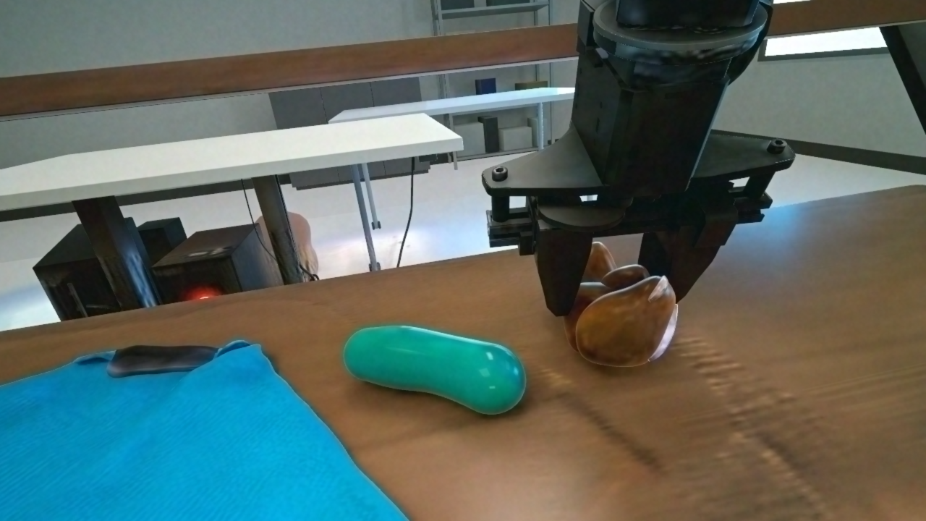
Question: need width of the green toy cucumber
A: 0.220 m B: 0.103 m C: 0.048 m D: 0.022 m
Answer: D

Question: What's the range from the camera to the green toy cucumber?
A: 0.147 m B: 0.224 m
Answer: A

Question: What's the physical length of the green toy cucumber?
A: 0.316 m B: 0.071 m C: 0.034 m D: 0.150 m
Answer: B

